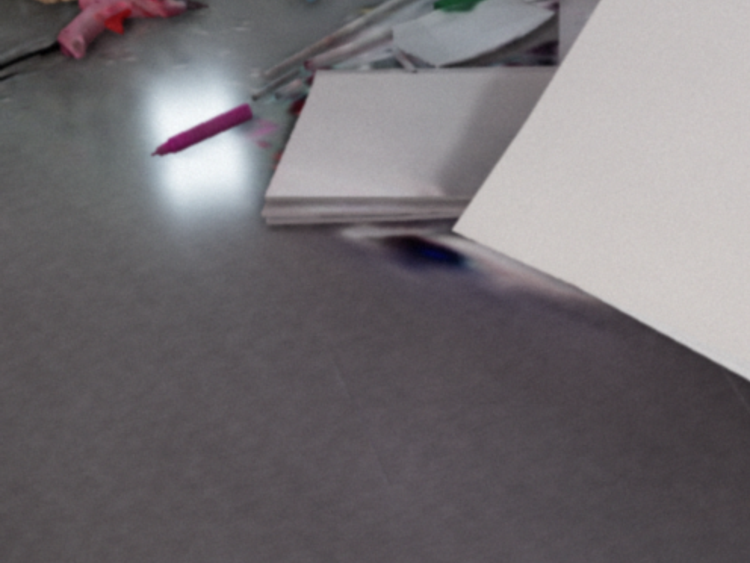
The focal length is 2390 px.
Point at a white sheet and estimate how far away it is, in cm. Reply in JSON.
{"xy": [517, 20], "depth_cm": 235.5}
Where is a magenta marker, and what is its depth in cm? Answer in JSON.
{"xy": [233, 117], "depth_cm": 224.8}
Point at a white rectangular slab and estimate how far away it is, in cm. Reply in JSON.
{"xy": [357, 206], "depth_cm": 212.9}
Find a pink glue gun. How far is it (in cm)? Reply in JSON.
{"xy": [150, 2], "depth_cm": 240.7}
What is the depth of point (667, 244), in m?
2.008
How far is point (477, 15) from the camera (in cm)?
235.8
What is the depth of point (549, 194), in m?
2.067
